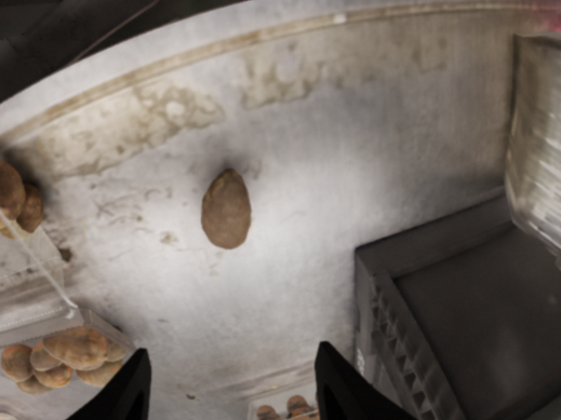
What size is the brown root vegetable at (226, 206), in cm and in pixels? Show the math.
True span ≈ 5.6 cm
Endpoints: (226, 168), (226, 249)
Span in pixels = 249 - 168 = 81 px
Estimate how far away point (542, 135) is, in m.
0.17
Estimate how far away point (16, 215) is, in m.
0.20
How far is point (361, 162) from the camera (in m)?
0.25
